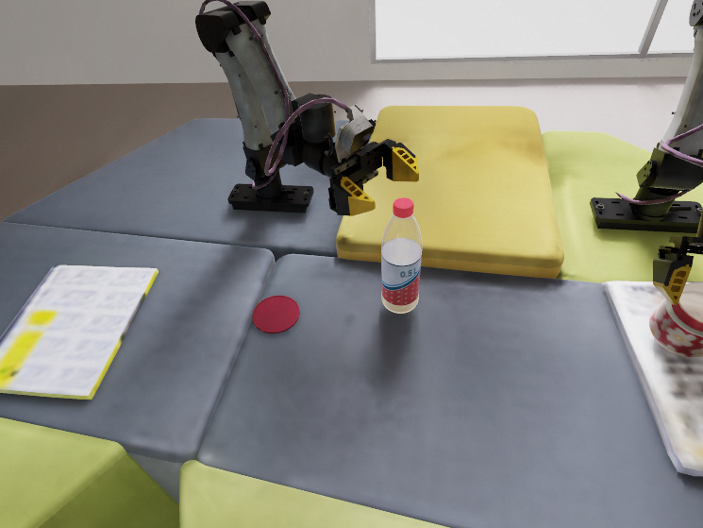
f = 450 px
<question>In three-dimensional space, how far apart are the red round coaster located at (279, 315) and pixel (253, 8)?</question>
<answer>about 53.6 centimetres</answer>
<question>does the camera sit more than 40 centimetres from the clear water bottle located at (402, 242)
(Y/N)</question>
<answer>Y</answer>
<question>Need depth of pixel (215, 40) from the camera.</question>
<answer>about 79.3 centimetres</answer>
<question>Compared with the red round coaster located at (279, 315), is pixel (684, 285) farther from the camera? (Y/N)</question>
<answer>N</answer>
<question>How far into the scene is pixel (458, 259), counting from the camera?</question>
<answer>about 88.7 centimetres</answer>
